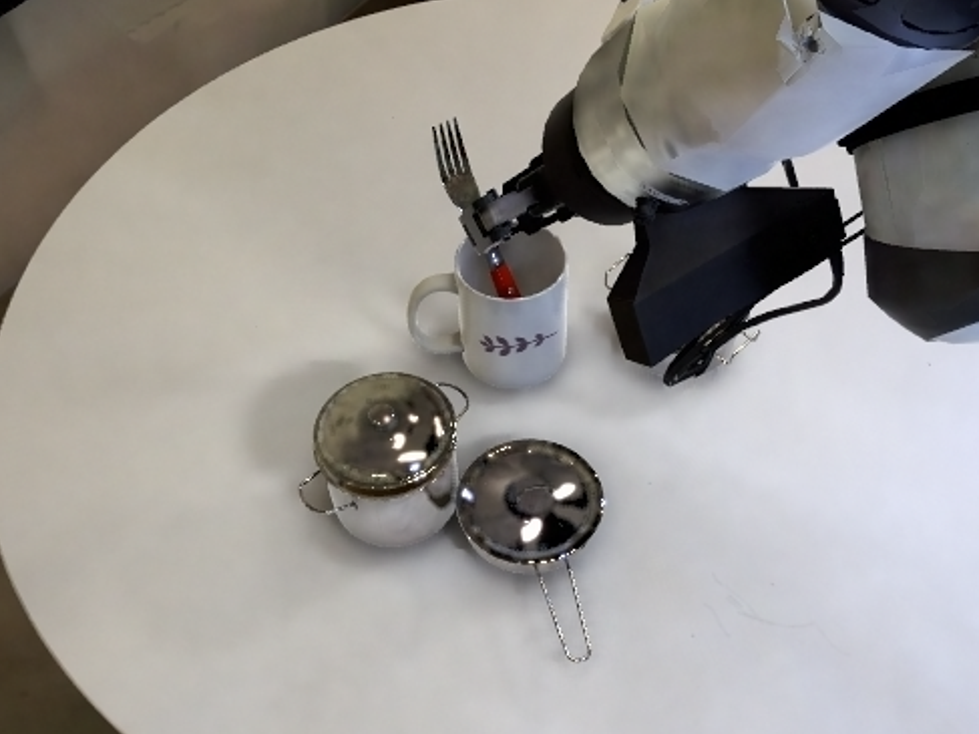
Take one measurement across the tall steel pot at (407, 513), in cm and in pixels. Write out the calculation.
Actual size ≈ 10.4 cm
Edges: (301, 502), (456, 489)
Size in the image = √((456 - 301)² + (502 - 489)²) = 156 px
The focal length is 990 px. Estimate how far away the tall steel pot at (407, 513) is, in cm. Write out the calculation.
Depth = focal length × actual size / size in the image = 990 × 10.4 / 156 = 66.0 cm
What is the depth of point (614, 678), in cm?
61.9
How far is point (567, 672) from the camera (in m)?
0.623
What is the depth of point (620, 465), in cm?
71.1
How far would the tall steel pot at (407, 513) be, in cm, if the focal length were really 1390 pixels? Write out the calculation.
Depth = focal length × actual size / size in the image = 1390 × 10.4 / 156 = 92.7 cm
